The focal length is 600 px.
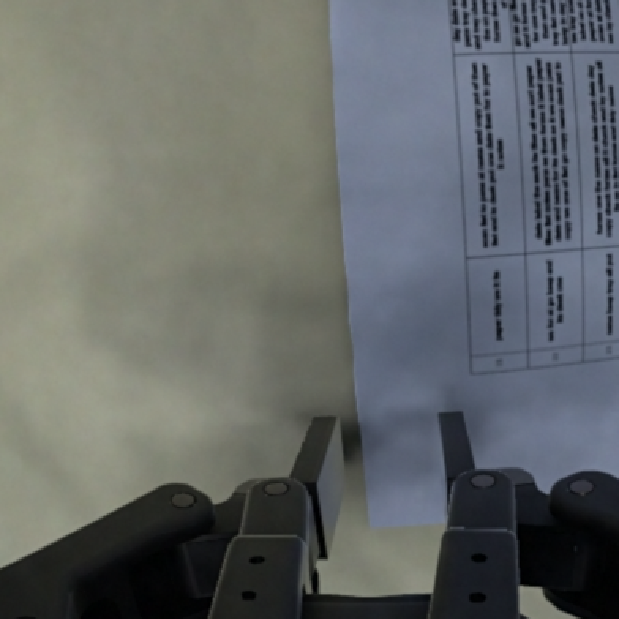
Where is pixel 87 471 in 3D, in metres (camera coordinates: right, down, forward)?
(-0.072, 0.053, 0.183)

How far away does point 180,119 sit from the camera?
153 mm

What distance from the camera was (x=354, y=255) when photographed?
0.507ft

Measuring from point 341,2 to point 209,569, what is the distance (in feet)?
0.45

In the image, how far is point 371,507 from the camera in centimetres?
17.2

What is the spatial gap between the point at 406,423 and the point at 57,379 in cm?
10.6

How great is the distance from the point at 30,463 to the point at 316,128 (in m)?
0.14

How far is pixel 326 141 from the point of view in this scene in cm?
15.0

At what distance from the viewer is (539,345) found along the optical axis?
154 millimetres

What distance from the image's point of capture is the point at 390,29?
14.0cm

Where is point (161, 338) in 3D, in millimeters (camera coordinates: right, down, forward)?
(-42, 9, 168)

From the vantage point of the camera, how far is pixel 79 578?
90 millimetres

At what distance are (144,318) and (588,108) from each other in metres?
0.13

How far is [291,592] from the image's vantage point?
0.260ft

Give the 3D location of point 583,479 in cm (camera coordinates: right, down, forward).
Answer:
(5.0, 3.4, 10.3)

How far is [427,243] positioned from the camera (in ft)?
0.50

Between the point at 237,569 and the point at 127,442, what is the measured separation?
0.10m

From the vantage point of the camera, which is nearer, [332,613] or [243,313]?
[332,613]

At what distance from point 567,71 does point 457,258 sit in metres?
0.06
